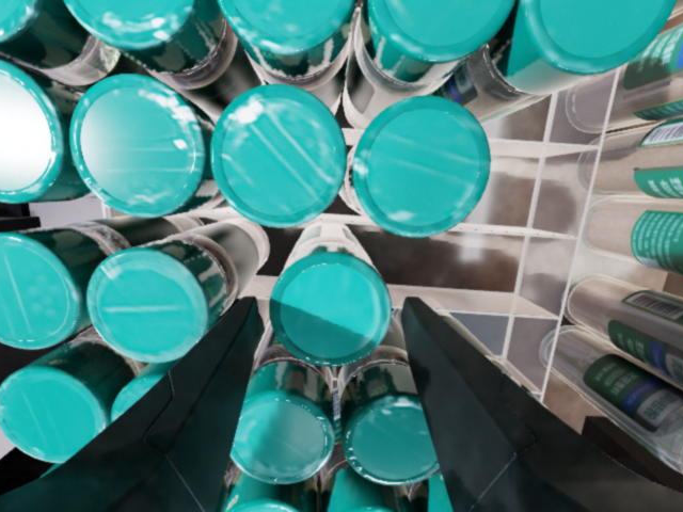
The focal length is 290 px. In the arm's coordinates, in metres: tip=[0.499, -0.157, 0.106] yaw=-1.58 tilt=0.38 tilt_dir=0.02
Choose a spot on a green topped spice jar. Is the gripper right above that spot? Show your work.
Green topped spice jar: pixel (11, 158)
Spot straight below the gripper: (328, 270)
Error right in the picture ~ -0.096 m
Error up in the picture ~ 0.049 m
Picture right, in the arm's axes = (cos(yaw), sin(yaw)) = (cos(-1.58), sin(-1.58)) = (-0.009, -1.000)
Picture up, in the arm's axes = (-sin(yaw), cos(yaw)) = (1.000, -0.009)
Move = error right * picture right + error up * picture up = -0.096 * (-0.009, -1.000) + 0.049 * (1.000, -0.009) = (0.050, 0.096) m
Goal = tip + move = (0.499, -0.157) + (0.050, 0.096) = (0.549, -0.061) m
Length of the move = sqrt(0.050**2 + 0.096**2) = 0.108 m
Lined up (within 0.02 m)? 0.108 >= 0.02, so no
